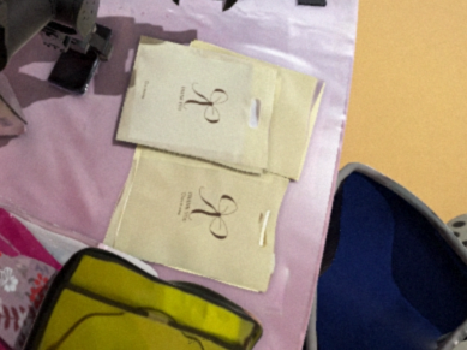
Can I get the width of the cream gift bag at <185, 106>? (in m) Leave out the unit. 0.31
